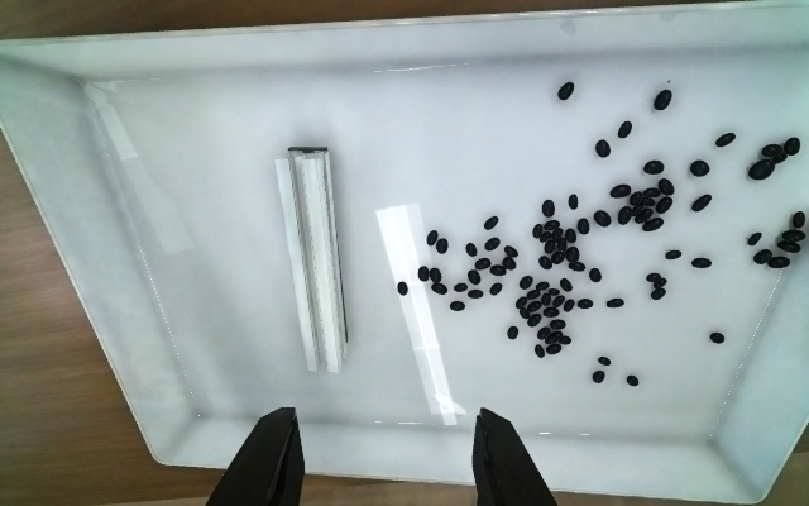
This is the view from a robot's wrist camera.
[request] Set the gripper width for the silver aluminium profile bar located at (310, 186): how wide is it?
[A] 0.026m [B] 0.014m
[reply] A
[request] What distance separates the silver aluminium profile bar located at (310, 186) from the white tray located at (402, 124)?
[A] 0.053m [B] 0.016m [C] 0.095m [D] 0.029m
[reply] A
